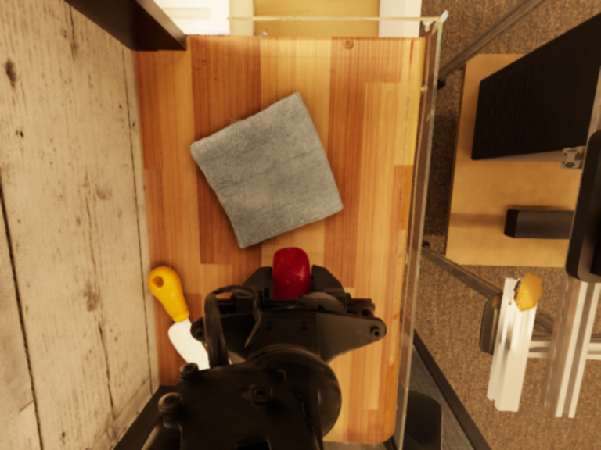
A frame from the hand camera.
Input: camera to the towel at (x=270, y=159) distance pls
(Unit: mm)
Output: 238 millimetres.
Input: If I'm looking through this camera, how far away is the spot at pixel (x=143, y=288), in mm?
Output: 256 millimetres.
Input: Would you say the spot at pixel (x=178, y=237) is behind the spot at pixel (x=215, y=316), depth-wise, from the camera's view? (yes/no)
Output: Yes.
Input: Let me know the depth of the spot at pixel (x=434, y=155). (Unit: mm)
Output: 751 millimetres.
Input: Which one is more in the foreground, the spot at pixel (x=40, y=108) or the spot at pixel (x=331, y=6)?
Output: The spot at pixel (x=40, y=108).
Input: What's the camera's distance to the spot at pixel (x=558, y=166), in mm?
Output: 583 millimetres.
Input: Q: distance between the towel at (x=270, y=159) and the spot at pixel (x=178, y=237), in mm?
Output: 115 millimetres.
